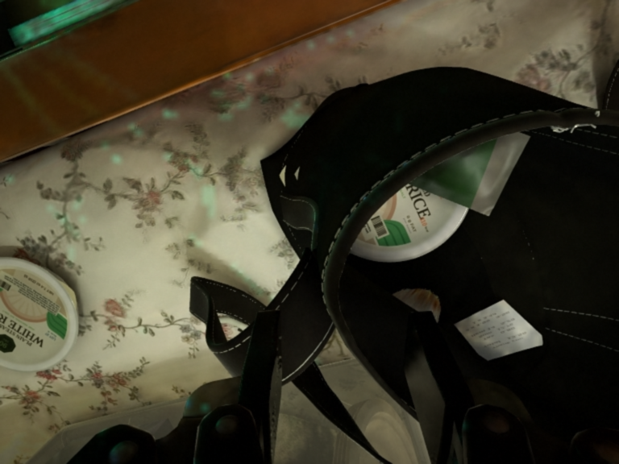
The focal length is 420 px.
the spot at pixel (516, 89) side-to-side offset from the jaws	Right 91 mm.
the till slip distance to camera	446 mm.
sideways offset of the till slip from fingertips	Right 201 mm.
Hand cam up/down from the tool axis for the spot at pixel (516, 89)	Up.
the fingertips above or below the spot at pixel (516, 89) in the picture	Below.
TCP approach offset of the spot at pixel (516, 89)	110 mm.
